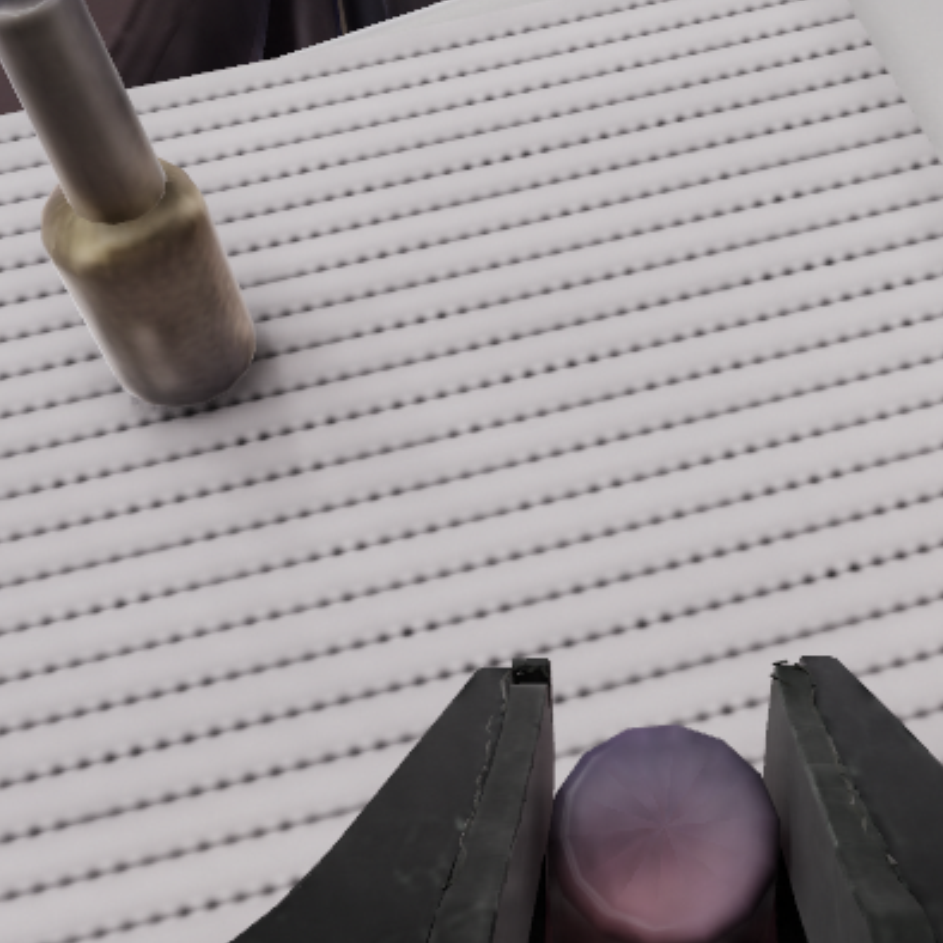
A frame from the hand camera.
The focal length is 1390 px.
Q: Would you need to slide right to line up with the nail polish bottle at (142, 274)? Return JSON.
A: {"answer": false}
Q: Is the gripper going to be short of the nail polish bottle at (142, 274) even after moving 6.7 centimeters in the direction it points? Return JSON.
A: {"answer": true}
